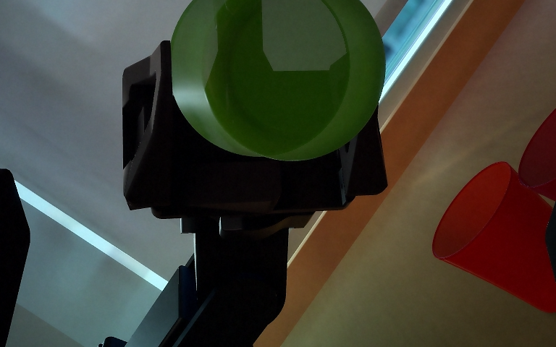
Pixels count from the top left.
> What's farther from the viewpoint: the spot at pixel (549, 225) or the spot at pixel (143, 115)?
the spot at pixel (143, 115)
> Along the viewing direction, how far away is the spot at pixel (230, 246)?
about 15.0 inches
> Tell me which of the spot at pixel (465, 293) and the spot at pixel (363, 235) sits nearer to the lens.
the spot at pixel (465, 293)
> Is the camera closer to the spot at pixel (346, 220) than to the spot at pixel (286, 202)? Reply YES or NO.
NO
